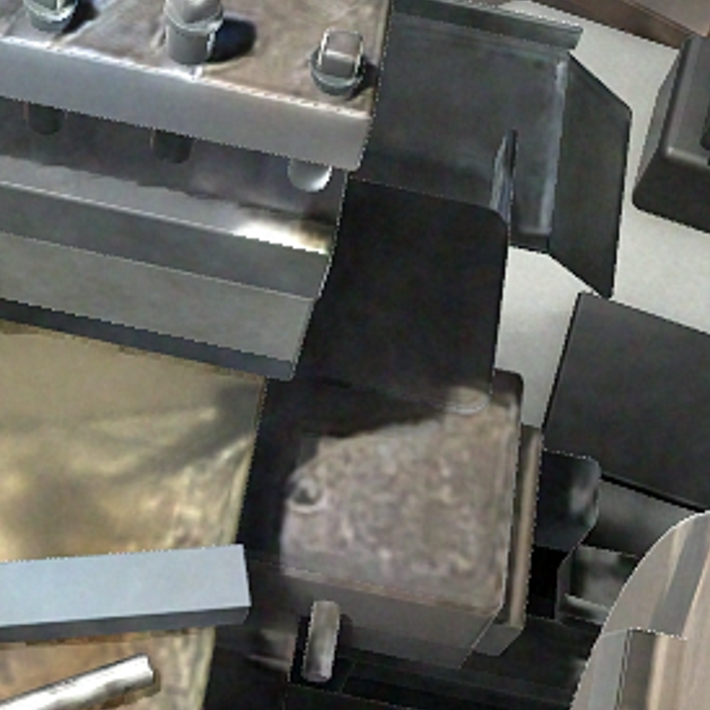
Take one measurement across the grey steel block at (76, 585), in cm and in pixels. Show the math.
Real span ≈ 2.4 cm
Opposite edges: (74, 557), (80, 636)
Span in the image = √((80 − 74)² + (636 − 557)²) = 79 px
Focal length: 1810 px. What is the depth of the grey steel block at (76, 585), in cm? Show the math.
Distance from the camera = focal length × real span / span in the image = 1810 × 2.4 / 79 = 55.0 cm
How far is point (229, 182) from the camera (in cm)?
52.7
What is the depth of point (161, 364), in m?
0.602
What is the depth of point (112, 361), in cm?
60.0
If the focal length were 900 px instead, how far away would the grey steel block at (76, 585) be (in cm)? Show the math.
Distance from the camera = focal length × real span / span in the image = 900 × 2.4 / 79 = 27.3 cm
